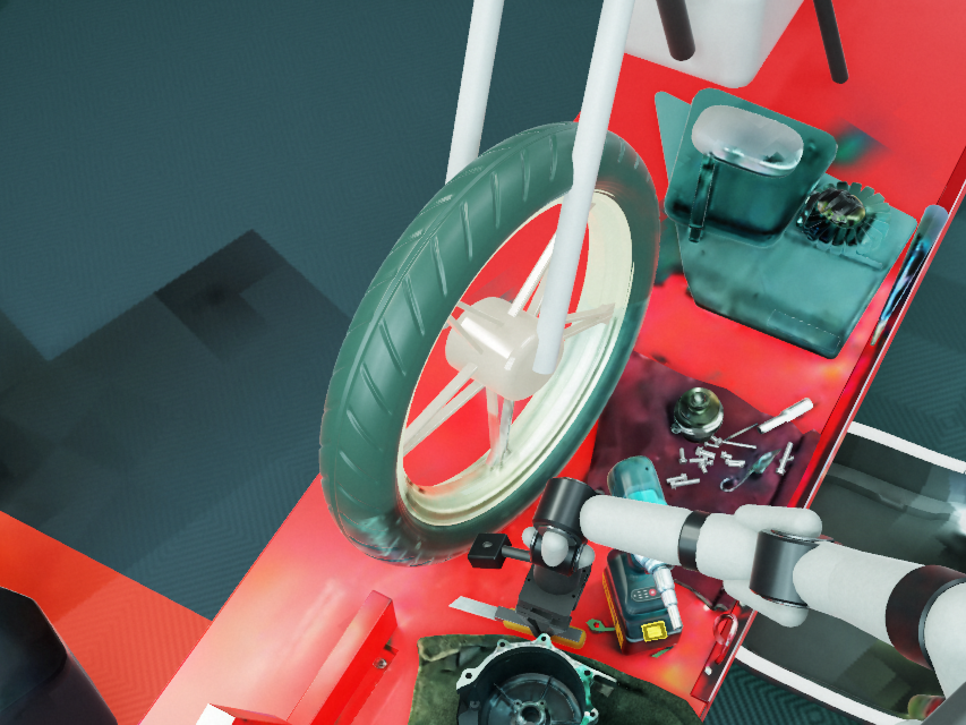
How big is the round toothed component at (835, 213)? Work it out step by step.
Physical span ≈ 12.8 cm
Endpoints: (806, 200), (885, 237)
Span in pixels = √((885 - 806)² + (237 - 200)²) = 87 px
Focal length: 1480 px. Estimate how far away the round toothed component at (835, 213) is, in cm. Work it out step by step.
Distance from the camera = focal length × physical span / span in pixels = 1480 × 12.8 / 87 = 217.7 cm
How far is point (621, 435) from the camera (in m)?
2.02
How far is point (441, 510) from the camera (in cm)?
179.4
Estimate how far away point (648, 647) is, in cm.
183.6
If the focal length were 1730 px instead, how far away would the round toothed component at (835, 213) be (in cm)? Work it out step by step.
Distance from the camera = focal length × physical span / span in pixels = 1730 × 12.8 / 87 = 254.5 cm
